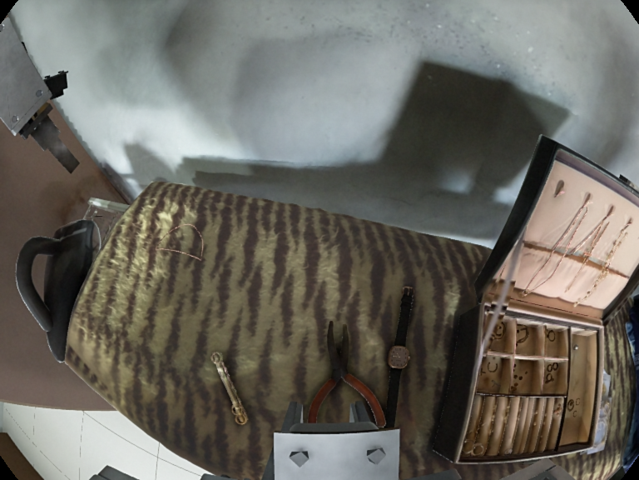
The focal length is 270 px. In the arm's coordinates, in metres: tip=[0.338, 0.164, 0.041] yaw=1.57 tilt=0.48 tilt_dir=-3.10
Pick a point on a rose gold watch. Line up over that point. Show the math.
Rose gold watch: pixel (399, 346)
Where the gripper would land: (326, 398)
Offset right in the image ≈ 0.073 m
Offset up in the image ≈ 0.048 m
Image right, in the arm's axes = (cos(yaw), sin(yaw)) = (cos(1.57), sin(1.57)) = (0.001, 1.000)
Image up, in the arm's axes = (-sin(yaw), cos(yaw)) = (-1.000, 0.001)
Move = offset right × image right + offset up × image up = 0.073 × (0.001, 1.000) + 0.048 × (-1.000, 0.001) = (-0.048, 0.073) m
Goal = tip + move = (0.338, 0.164) + (-0.048, 0.073) = (0.290, 0.237) m
Distance to move = √((-0.048)² + 0.073²) = 0.087 m
Lined up before the move (within 0.02 m)? 0.087 ≥ 0.02, so no
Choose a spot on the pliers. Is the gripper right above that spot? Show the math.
Pliers: pixel (337, 363)
Where the gripper would land: (326, 398)
Offset right in the image ≈ 0.011 m
Offset up in the image ≈ 0.034 m
Image right, in the arm's axes = (cos(yaw), sin(yaw)) = (cos(1.57), sin(1.57)) = (0.001, 1.000)
Image up, in the arm's axes = (-sin(yaw), cos(yaw)) = (-1.000, 0.001)
Move = offset right × image right + offset up × image up = 0.011 × (0.001, 1.000) + 0.034 × (-1.000, 0.001) = (-0.034, 0.011) m
Goal = tip + move = (0.338, 0.164) + (-0.034, 0.011) = (0.304, 0.175) m
Distance to move = √((-0.034)² + 0.011²) = 0.036 m
Lined up (within 0.02 m)? 0.036 ≥ 0.02, so no
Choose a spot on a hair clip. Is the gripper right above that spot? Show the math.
Hair clip: pixel (220, 368)
Where the gripper would land: (326, 398)
Offset right in the image ≈ -0.101 m
Offset up in the image ≈ 0.024 m
Image right, in the arm's axes = (cos(yaw), sin(yaw)) = (cos(1.57), sin(1.57)) = (0.001, 1.000)
Image up, in the arm's axes = (-sin(yaw), cos(yaw)) = (-1.000, 0.001)
Move = offset right × image right + offset up × image up = -0.101 × (0.001, 1.000) + 0.024 × (-1.000, 0.001) = (-0.024, -0.101) m
Goal = tip + move = (0.338, 0.164) + (-0.024, -0.101) = (0.314, 0.063) m
Distance to move = √((-0.024)² + (-0.101)²) = 0.104 m
Lined up (within 0.02 m)? 0.104 ≥ 0.02, so no
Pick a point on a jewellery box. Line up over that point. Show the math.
Jewellery box: pixel (576, 272)
Where the gripper would land: (326, 398)
Offset right in the image ≈ 0.233 m
Offset up in the image ≈ 0.075 m
Image right, in the arm's axes = (cos(yaw), sin(yaw)) = (cos(1.57), sin(1.57)) = (0.001, 1.000)
Image up, in the arm's axes = (-sin(yaw), cos(yaw)) = (-1.000, 0.001)
Move = offset right × image right + offset up × image up = 0.233 × (0.001, 1.000) + 0.075 × (-1.000, 0.001) = (-0.075, 0.233) m
Goal = tip + move = (0.338, 0.164) + (-0.075, 0.233) = (0.263, 0.397) m
Distance to move = √((-0.075)² + 0.233²) = 0.245 m
Lined up before the move (within 0.02 m)? 0.245 ≥ 0.02, so no
